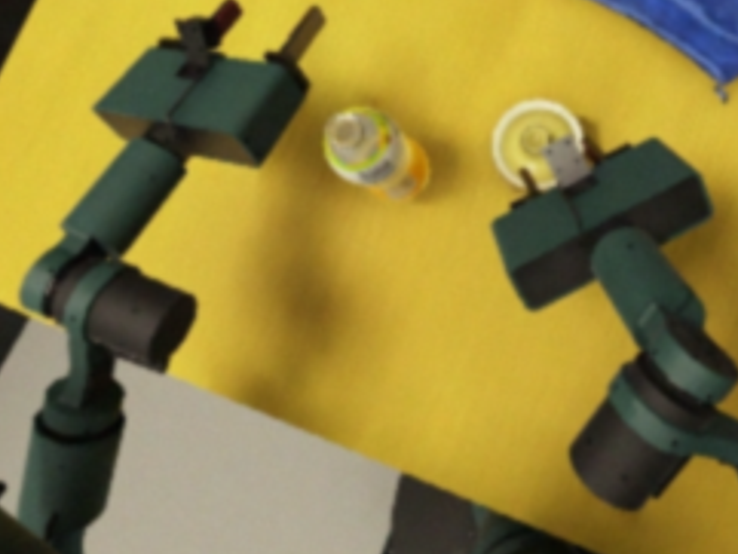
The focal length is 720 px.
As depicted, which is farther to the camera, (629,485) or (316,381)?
(316,381)

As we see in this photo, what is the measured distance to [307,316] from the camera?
80.9cm

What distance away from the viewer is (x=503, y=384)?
74.9 centimetres

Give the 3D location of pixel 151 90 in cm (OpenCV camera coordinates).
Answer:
(-16.6, -15.4, 64.1)

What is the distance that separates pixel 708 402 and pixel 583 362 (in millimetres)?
373

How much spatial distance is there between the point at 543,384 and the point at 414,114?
31.7cm

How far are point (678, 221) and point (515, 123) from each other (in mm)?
251

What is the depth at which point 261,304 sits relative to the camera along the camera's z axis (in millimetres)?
823

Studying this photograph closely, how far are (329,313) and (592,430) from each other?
43.9 cm

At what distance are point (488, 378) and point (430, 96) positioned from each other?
306 millimetres

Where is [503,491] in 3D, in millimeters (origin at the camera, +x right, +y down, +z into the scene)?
(141, 216, 746)

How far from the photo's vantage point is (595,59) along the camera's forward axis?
28.70 inches

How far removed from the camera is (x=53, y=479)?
2.053 ft

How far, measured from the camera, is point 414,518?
1.25m

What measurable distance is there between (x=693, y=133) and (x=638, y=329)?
393 millimetres

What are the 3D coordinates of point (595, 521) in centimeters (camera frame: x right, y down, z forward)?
(23.0, 24.6, 71.9)

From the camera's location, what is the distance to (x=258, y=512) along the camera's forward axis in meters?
1.61

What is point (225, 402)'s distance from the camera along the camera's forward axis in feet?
5.37

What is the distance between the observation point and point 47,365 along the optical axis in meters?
1.74
